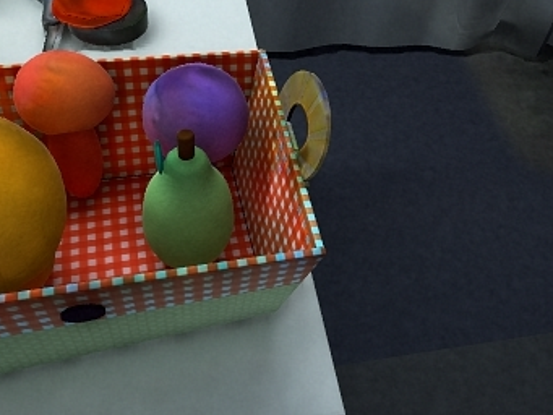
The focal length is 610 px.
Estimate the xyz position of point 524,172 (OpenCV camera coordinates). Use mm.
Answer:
(675, -94, 1604)

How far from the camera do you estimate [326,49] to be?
186.2 centimetres

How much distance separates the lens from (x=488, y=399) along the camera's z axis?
1220 millimetres

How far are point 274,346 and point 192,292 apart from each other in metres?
0.089

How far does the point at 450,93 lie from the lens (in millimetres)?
1782

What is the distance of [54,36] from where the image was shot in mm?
581

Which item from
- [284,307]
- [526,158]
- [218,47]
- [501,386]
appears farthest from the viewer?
[526,158]

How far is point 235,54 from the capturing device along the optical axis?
44.6 centimetres

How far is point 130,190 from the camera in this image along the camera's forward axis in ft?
1.586

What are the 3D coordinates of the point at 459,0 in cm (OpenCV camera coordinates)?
(54.5, -61.5, 173.0)

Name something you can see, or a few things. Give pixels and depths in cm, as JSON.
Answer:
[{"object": "green toy pear", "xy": [197, 224], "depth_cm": 39.0}, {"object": "toy peach", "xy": [80, 83], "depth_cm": 40.3}]

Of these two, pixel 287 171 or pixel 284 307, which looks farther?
pixel 284 307

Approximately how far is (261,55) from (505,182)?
128.9 cm

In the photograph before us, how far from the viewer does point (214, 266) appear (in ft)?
1.100

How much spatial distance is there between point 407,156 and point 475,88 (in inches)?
15.73

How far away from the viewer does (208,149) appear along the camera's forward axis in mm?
411

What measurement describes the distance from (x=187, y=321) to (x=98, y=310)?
0.236 ft

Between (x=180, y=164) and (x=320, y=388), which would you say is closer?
(x=180, y=164)
